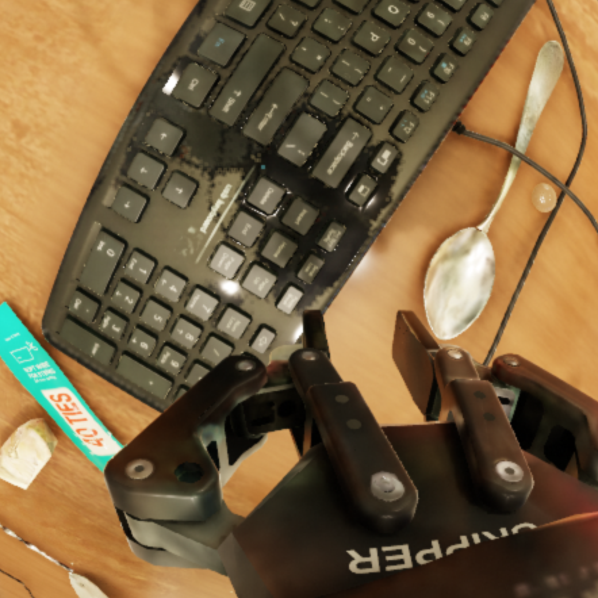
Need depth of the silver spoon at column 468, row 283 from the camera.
approximately 23.4 cm
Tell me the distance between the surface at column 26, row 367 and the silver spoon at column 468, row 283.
approximately 28.5 cm
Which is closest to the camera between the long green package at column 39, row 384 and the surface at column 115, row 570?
the long green package at column 39, row 384
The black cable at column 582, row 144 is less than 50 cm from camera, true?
yep
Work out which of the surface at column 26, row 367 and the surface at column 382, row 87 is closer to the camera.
the surface at column 382, row 87
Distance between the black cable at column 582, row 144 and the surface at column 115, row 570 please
approximately 51.6 cm
